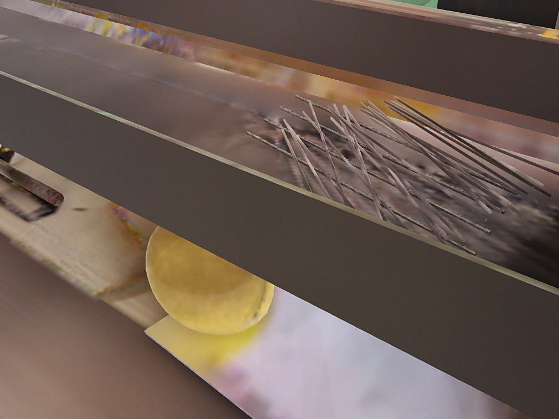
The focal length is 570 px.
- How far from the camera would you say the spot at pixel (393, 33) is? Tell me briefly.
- Somewhere near 28.6 centimeters.
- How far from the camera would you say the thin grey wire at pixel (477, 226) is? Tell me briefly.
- Somewhere near 22.1 centimeters.
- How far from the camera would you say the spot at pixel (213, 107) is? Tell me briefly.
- Somewhere near 31.9 centimeters.
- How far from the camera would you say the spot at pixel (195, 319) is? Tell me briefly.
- Somewhere near 27.6 centimeters.
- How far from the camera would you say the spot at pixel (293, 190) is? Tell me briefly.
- Somewhere near 17.2 centimeters.
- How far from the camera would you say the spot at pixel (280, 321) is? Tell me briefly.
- Somewhere near 30.0 centimeters.
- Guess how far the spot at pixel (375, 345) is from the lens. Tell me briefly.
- Approximately 28.2 centimeters.
